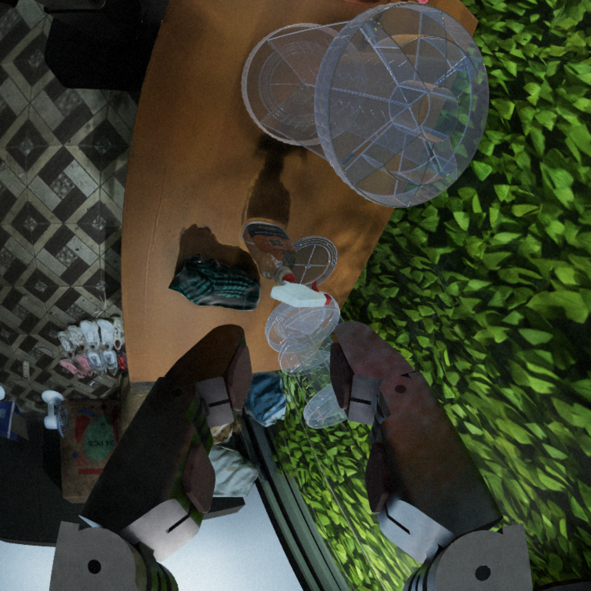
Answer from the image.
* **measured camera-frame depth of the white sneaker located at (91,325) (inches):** 61.5
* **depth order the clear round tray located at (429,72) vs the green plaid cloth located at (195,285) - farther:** green plaid cloth
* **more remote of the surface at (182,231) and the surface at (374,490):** surface at (182,231)
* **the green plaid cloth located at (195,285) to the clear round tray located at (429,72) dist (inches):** 21.1
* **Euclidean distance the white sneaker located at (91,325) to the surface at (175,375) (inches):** 75.1
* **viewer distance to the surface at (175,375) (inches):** 5.0
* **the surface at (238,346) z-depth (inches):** 6.0
